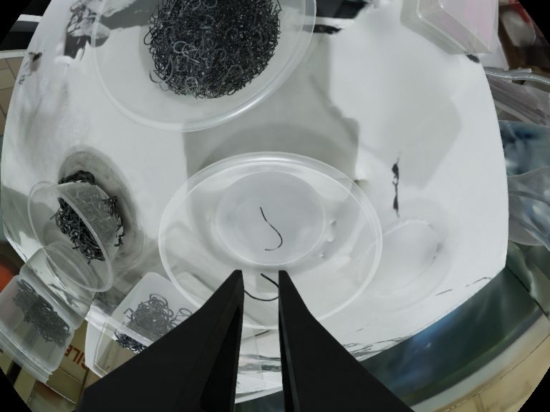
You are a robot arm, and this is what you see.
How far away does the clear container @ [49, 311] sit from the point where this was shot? The distance between the lens and the clear container @ [49, 311] is 10.7cm.
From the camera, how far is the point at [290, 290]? The point at [290, 290] is at a depth of 7.0cm.
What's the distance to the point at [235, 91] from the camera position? From where the picture was taken, the point at [235, 91] is about 10.1cm away.
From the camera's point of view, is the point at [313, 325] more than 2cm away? yes
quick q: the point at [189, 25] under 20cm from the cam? yes
